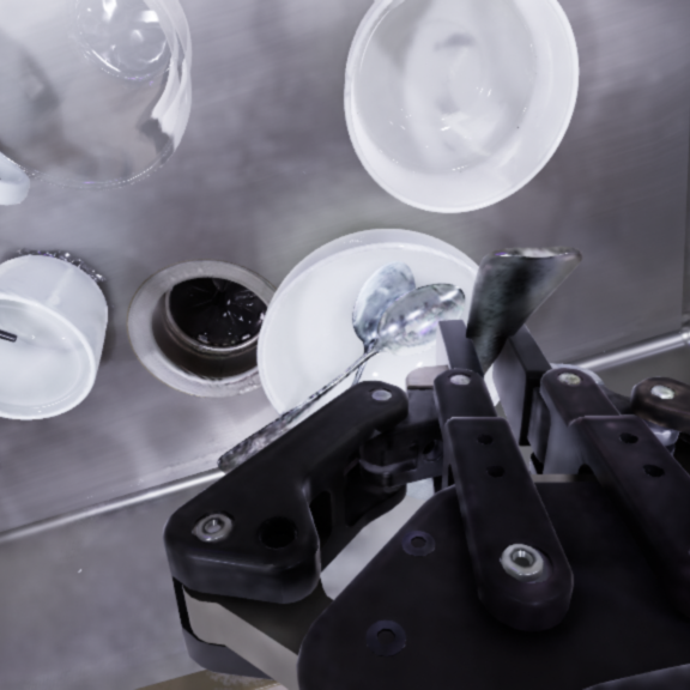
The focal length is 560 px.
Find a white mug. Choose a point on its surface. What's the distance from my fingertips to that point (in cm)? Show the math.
Where the fingertips would meet: at (477, 350), depth: about 17.2 cm
White mug: at (72, 339), depth: about 32.3 cm
Forward = object depth - fingertip depth = 32.3 - 17.2 = 15.1 cm
Right of the fingertips: about -20.7 cm
Down from the fingertips: about -0.5 cm
Distance = sqrt(forward^2 + right^2 + down^2) = sqrt(15.1^2 + (-20.7)^2 + (-0.5)^2) = 25.6 cm
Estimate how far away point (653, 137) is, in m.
0.355
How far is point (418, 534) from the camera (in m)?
0.086
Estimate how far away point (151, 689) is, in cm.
33.1
